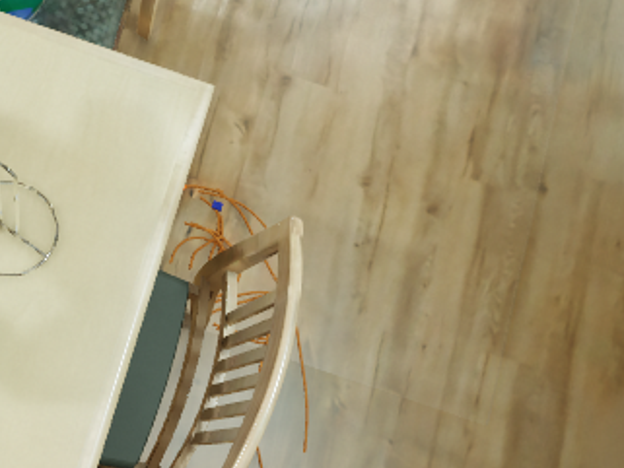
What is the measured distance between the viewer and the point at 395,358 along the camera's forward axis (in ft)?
8.196

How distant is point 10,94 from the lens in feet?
5.356

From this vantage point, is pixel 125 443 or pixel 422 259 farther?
pixel 422 259

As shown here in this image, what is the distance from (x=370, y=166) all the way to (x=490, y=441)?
29.96 inches

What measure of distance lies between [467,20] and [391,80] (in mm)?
306

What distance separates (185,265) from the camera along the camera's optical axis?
7.946 ft

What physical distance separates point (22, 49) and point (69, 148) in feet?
0.613

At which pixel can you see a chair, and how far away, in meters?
[273,241], 1.659 meters

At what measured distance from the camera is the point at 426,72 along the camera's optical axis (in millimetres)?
2739

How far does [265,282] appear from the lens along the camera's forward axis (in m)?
2.462

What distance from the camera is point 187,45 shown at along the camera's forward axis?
2577 millimetres

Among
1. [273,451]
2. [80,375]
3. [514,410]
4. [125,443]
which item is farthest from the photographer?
[514,410]

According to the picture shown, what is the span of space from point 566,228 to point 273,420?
0.964 metres

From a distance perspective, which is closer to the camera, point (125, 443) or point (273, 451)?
point (125, 443)

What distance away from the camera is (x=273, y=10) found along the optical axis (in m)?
2.668

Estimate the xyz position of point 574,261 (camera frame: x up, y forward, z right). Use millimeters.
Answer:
(-73, 2703, 698)

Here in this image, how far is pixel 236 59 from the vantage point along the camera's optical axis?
2.603 metres

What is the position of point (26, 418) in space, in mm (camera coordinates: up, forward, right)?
(-279, 1504, -431)
